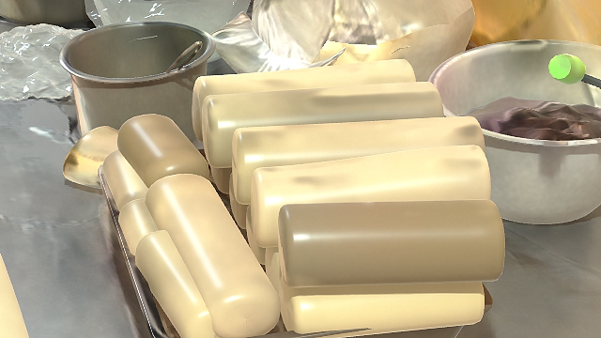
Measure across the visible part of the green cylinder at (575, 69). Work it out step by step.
Real size: about 1.8 cm
Endpoints: (573, 83), (577, 57)
Size in pixels = sqrt((577 - 573)^2 + (83 - 57)^2) = 26 px
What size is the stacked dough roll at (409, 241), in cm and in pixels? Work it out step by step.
Real size: about 13.9 cm
Endpoints: (278, 246), (505, 239)
Size in pixels = sqrt((505 - 278)^2 + (246 - 239)^2) = 227 px
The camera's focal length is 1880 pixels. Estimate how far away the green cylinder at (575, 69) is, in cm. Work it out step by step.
Distance from the camera = focal length * real size / size in pixels = 1880 * 1.8 / 26 = 130.2 cm
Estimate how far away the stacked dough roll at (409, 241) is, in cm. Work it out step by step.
Distance from the camera = focal length * real size / size in pixels = 1880 * 13.9 / 227 = 115.1 cm
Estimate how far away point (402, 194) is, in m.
1.206
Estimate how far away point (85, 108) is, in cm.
153.8
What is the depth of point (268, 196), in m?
1.195
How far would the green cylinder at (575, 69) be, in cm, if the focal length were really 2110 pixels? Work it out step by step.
Distance from the camera = focal length * real size / size in pixels = 2110 * 1.8 / 26 = 146.1 cm
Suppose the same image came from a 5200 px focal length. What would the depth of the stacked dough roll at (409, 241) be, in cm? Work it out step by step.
Distance from the camera = focal length * real size / size in pixels = 5200 * 13.9 / 227 = 318.4 cm
